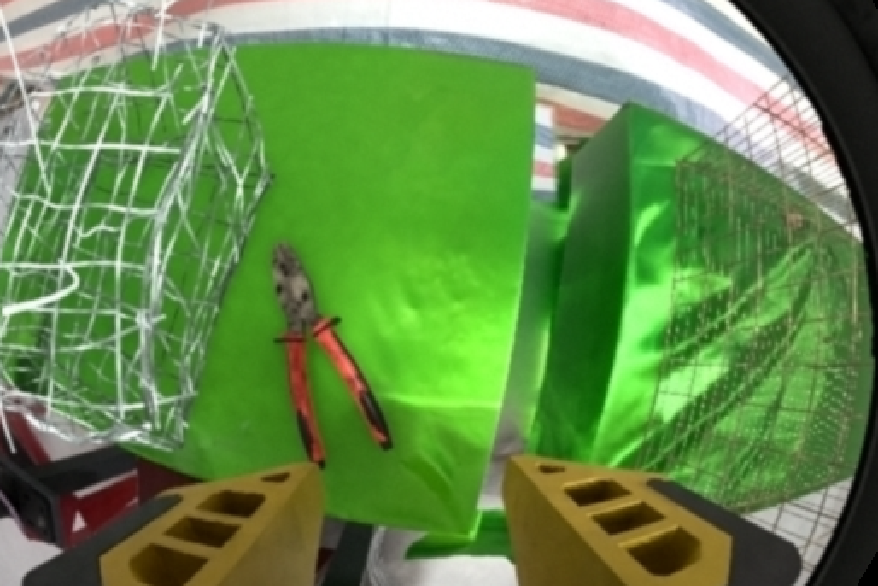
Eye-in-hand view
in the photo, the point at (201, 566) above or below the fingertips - below
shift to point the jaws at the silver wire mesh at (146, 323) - left: 102 millimetres, up: 19 millimetres
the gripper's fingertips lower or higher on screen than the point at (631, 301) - lower
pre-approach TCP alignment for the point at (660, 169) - right: 244 millimetres, up: 91 millimetres
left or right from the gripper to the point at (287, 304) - left
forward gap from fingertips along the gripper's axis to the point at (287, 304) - 191 millimetres
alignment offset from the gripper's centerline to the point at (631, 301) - right: 189 millimetres, down: 22 millimetres
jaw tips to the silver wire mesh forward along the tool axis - 47 millimetres
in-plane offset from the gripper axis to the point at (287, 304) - left: 87 millimetres, down: 24 millimetres
